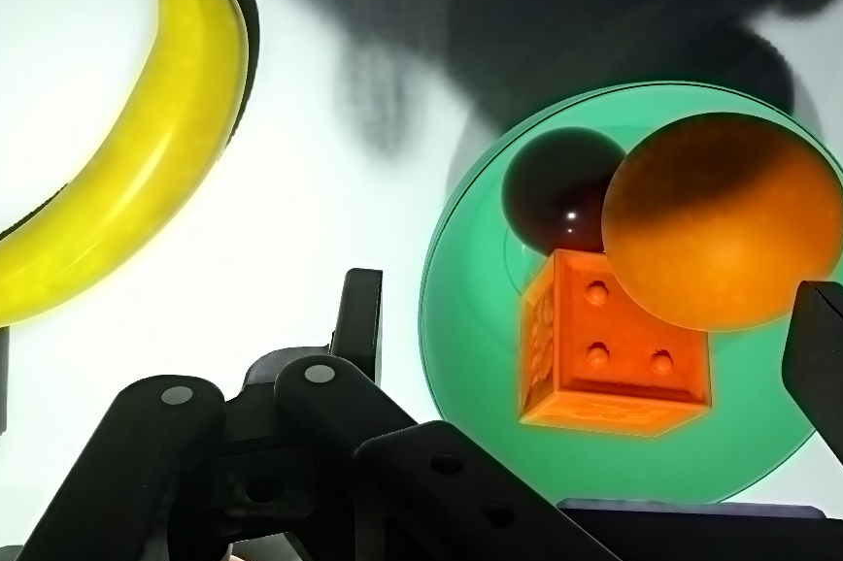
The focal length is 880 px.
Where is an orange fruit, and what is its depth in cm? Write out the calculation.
Position in the image: (740, 248)
Opposite edges: (724, 111), (724, 331)
Apparent size = 331 - 111 = 220 px
Actual size ~ 6.6 cm
Depth = focal length * actual size / apparent size = 880 * 6.6 / 220 = 26.4 cm
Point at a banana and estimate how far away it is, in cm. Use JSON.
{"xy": [95, 232], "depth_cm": 31.3}
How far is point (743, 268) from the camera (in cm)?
24.6
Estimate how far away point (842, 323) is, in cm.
14.0
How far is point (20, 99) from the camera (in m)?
0.332
